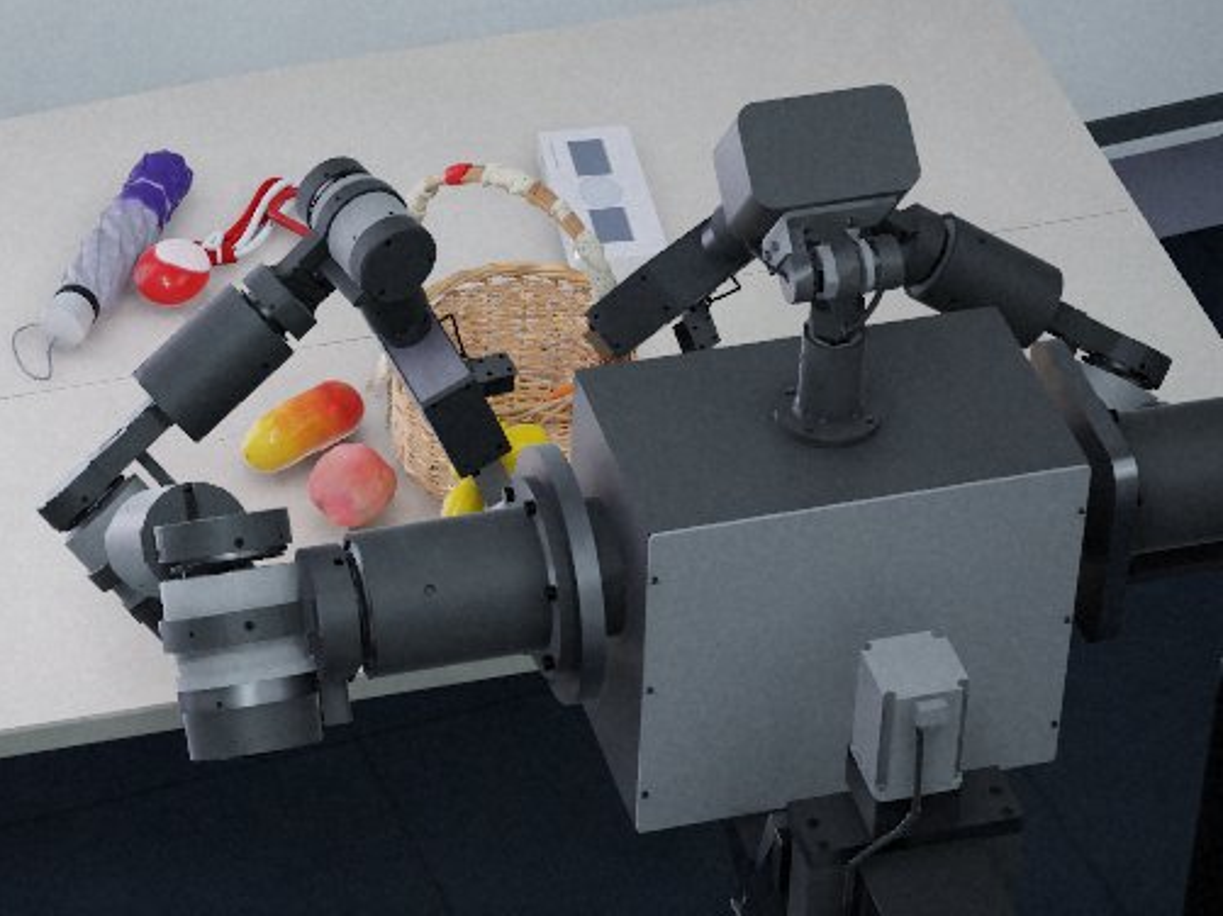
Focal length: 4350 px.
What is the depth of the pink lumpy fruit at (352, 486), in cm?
328.9
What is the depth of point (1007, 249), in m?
3.07
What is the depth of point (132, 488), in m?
2.98
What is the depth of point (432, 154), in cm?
374.1
